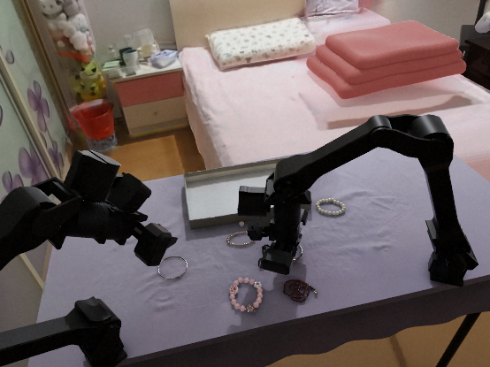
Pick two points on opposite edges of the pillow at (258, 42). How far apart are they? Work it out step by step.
Actual size: about 69.2 cm
Edges: (211, 51), (311, 34)
Size in the image = sqrt((311 - 211)^2 + (51 - 34)^2) = 101 px
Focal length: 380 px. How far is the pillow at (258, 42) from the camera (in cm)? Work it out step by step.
Depth = focal length * actual size / size in the image = 380 * 69.2 / 101 = 260.4 cm
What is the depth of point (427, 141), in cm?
60.7
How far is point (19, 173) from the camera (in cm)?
184.5
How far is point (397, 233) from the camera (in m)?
0.961
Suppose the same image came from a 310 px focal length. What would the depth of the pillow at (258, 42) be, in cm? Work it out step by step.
Depth = focal length * actual size / size in the image = 310 * 69.2 / 101 = 212.4 cm
